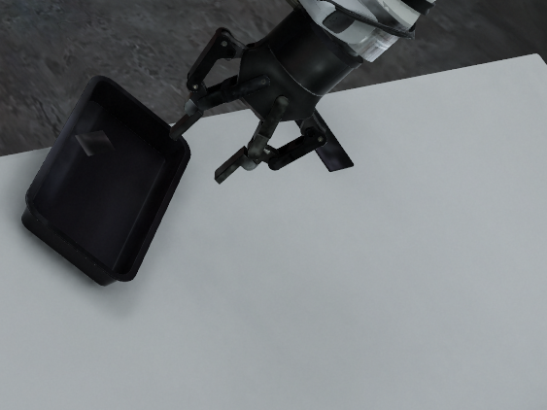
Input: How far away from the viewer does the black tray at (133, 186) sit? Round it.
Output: 2.0 m.
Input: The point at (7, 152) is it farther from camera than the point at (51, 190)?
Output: Yes.
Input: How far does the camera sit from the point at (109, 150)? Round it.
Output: 2.0 m.
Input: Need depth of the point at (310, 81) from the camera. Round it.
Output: 1.9 m.
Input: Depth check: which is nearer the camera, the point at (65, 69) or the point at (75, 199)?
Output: The point at (75, 199).
